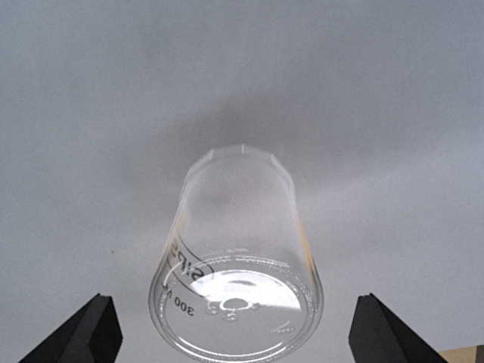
Give the along-axis distance from the fingertip plane to the spot at x=229, y=55.
(A) 0.04m
(B) 0.08m
(B)
What's the left-right and up-down distance between where the gripper is pointing and the spot at x=310, y=4?
(A) 0.04m left and 0.12m up
(B) 0.04m right and 0.12m up
(C) 0.04m left and 0.12m down
(D) 0.04m right and 0.12m down
(B)
Tell me the along-axis distance from the gripper's tips to the spot at x=368, y=280.
(A) 0.02m
(B) 0.01m
(C) 0.04m
(D) 0.08m
(D)
With depth held fixed, what translation aligns the gripper with the spot at x=229, y=55?
(A) 0.00m left and 0.09m up
(B) 0.00m left and 0.09m down
(A)
